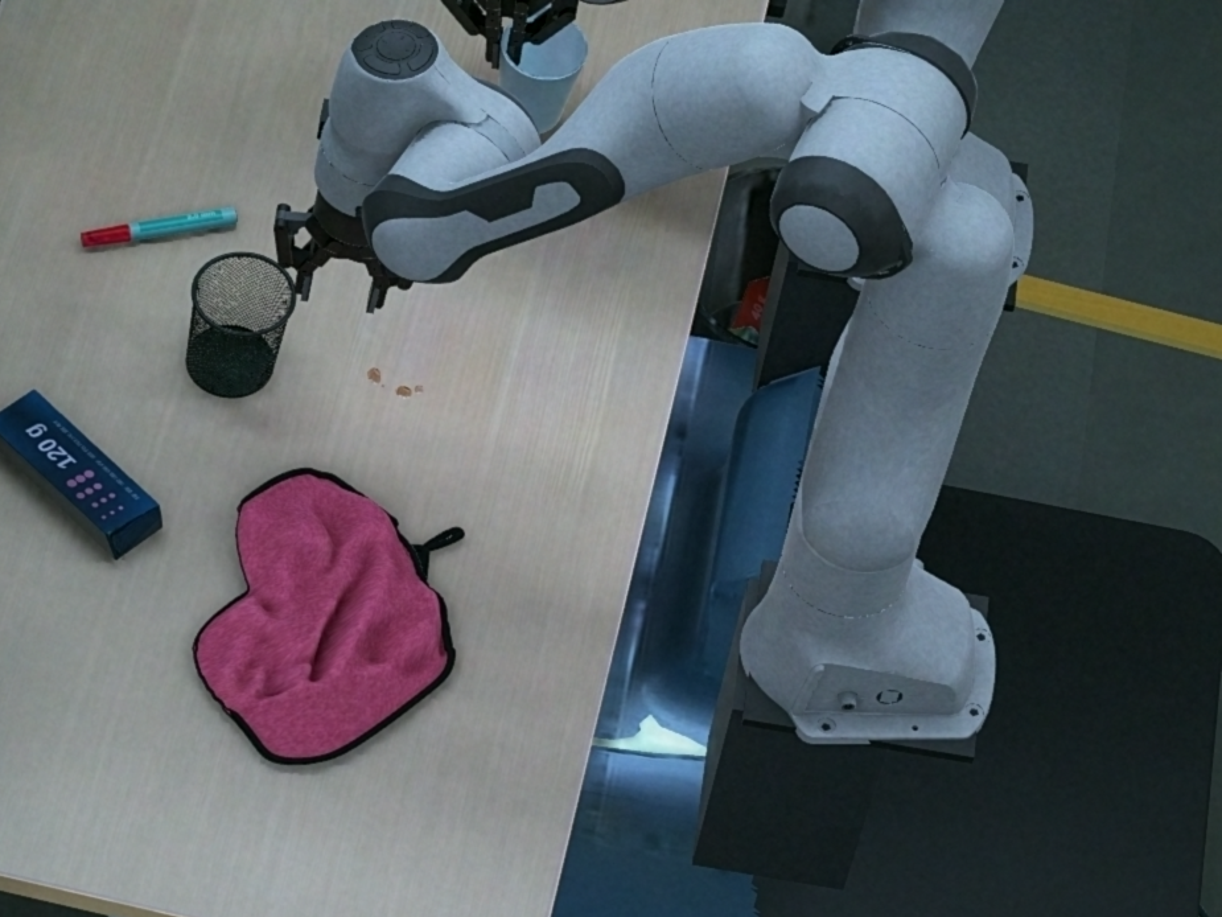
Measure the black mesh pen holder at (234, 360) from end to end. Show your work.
Real size ~ 13.4 cm
Opposite edges: (234, 398), (247, 252)
Size in the image = sqrt((247 - 234)**2 + (398 - 252)**2) = 147 px
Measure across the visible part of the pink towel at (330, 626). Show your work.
Real size ~ 19.8 cm
Opposite edges: (236, 596), (453, 666)
Size in the image = sqrt((453 - 236)**2 + (666 - 596)**2) = 228 px
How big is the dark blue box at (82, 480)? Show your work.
Real size ~ 17.2 cm
Opposite edges: (5, 408), (145, 539)
Size in the image = sqrt((145 - 5)**2 + (539 - 408)**2) = 192 px
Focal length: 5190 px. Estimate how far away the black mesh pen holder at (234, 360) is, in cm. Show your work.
Distance from the camera = focal length * real size / size in the image = 5190 * 13.4 / 147 = 473.1 cm
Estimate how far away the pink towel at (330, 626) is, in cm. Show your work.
Distance from the camera = focal length * real size / size in the image = 5190 * 19.8 / 228 = 450.7 cm
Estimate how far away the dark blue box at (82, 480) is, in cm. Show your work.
Distance from the camera = focal length * real size / size in the image = 5190 * 17.2 / 192 = 464.9 cm
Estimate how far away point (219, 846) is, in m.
4.366
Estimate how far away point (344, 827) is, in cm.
439.0
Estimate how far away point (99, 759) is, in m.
4.402
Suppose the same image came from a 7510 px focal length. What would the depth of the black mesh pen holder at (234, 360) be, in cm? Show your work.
Distance from the camera = focal length * real size / size in the image = 7510 * 13.4 / 147 = 684.6 cm
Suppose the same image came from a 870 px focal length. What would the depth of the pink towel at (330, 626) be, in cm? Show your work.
Distance from the camera = focal length * real size / size in the image = 870 * 19.8 / 228 = 75.6 cm
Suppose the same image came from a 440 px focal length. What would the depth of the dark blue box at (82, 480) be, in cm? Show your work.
Distance from the camera = focal length * real size / size in the image = 440 * 17.2 / 192 = 39.4 cm
